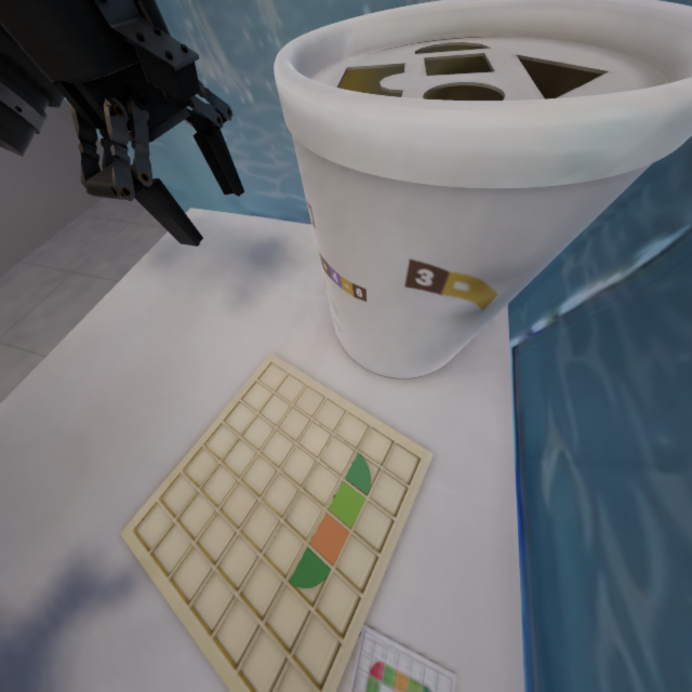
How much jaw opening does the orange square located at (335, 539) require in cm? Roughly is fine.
~3 cm
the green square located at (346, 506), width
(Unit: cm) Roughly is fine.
~3 cm
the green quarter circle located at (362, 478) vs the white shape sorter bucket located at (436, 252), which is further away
the green quarter circle
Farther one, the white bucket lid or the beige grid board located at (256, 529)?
the beige grid board
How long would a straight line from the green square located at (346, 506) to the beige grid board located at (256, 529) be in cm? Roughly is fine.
~9 cm
